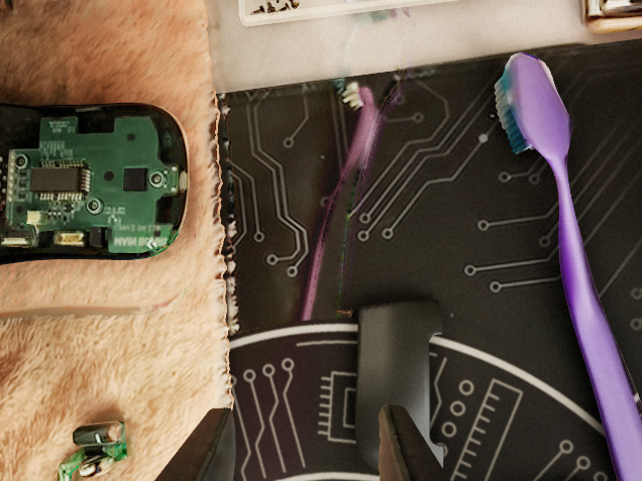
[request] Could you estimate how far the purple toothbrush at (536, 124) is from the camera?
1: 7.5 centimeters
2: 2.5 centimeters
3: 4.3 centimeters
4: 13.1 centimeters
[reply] 4
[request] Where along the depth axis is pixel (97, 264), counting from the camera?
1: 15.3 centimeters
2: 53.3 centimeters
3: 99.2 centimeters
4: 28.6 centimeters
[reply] 1
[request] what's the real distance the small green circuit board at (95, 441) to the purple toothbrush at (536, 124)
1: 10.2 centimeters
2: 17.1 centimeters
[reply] 2
